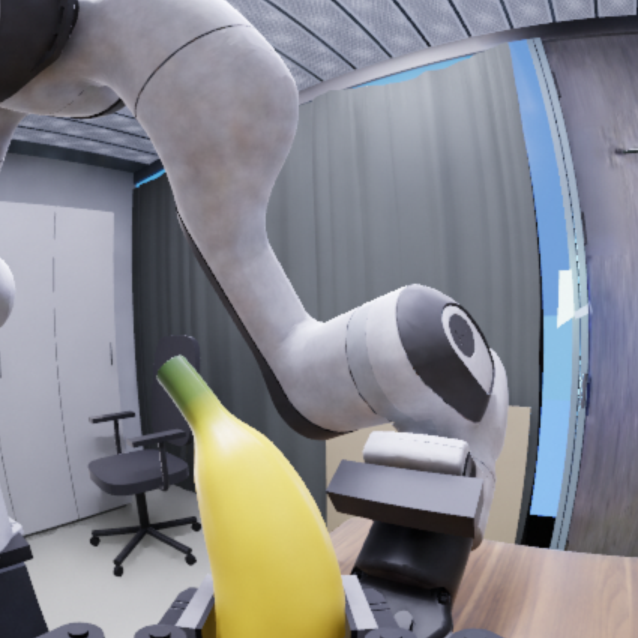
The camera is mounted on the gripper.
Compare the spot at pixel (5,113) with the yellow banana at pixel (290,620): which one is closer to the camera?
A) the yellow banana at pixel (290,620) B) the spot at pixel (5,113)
A
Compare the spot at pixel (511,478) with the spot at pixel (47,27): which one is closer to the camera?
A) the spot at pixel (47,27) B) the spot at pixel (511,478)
A
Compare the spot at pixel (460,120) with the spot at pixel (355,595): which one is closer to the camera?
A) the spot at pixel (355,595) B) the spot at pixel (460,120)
A
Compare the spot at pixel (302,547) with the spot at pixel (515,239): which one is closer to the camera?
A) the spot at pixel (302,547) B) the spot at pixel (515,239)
A
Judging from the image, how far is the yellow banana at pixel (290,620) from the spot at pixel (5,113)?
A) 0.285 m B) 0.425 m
B
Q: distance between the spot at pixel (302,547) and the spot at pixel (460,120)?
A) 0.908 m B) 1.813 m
B
